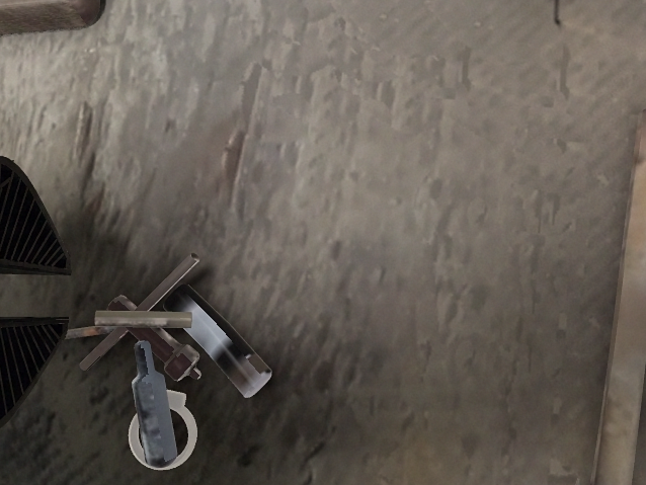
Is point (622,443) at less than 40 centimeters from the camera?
yep
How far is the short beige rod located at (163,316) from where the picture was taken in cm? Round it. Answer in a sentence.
It's roughly 21 centimeters from the lens.
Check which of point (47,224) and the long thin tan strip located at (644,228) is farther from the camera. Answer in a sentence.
I'd go with the long thin tan strip located at (644,228).
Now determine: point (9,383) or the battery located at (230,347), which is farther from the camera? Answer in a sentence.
The battery located at (230,347) is further away.
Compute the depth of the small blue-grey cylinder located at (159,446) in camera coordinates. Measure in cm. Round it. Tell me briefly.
Around 21 centimeters.
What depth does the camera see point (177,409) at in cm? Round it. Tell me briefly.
Around 22 centimeters.
